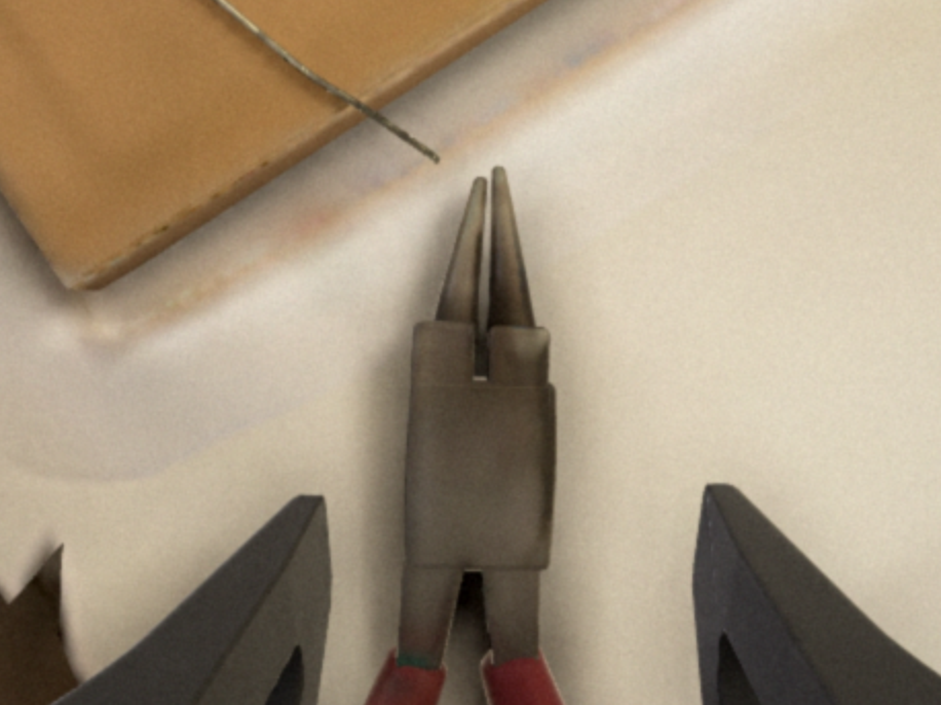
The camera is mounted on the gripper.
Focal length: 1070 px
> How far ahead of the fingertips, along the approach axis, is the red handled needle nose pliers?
0.7 centimeters
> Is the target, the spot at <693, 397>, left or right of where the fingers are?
right
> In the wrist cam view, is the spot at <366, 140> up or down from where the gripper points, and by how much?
up 3.0 centimeters
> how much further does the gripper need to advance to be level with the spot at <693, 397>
2.0 centimeters
